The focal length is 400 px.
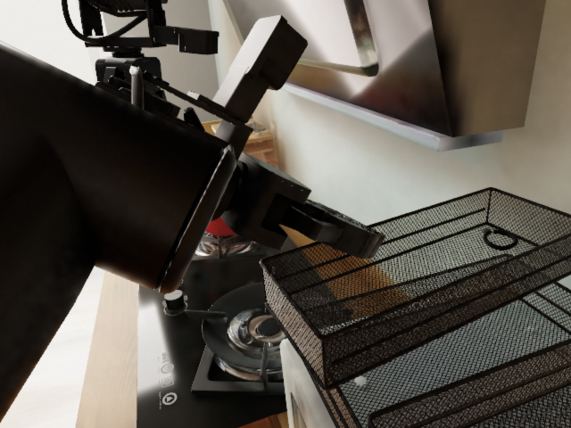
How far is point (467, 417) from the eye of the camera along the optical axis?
275 mm

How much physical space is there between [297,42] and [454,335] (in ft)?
1.105

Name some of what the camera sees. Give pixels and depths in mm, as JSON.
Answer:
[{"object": "black mesh drawer", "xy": [428, 274], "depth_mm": 395}, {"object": "stove fixture", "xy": [213, 322], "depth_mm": 733}]

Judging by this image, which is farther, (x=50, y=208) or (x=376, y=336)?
(x=376, y=336)

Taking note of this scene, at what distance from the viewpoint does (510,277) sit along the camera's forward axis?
337 mm

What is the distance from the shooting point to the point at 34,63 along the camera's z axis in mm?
166

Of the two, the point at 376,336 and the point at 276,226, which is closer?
the point at 376,336

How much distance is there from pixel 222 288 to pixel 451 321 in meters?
0.652

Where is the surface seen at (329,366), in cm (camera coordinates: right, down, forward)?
(3.1, 10.5, 27.8)

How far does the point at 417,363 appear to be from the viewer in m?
0.394

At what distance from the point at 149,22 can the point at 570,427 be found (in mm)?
584

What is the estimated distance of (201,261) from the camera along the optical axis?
1.017 metres

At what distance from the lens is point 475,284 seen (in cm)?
31.9

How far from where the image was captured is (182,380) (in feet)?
2.231

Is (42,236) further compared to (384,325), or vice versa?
(384,325)

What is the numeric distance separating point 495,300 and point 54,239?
33.4cm

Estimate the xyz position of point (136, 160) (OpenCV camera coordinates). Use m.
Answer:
(-0.060, -0.021, 0.159)

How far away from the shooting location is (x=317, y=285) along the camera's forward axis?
394 millimetres
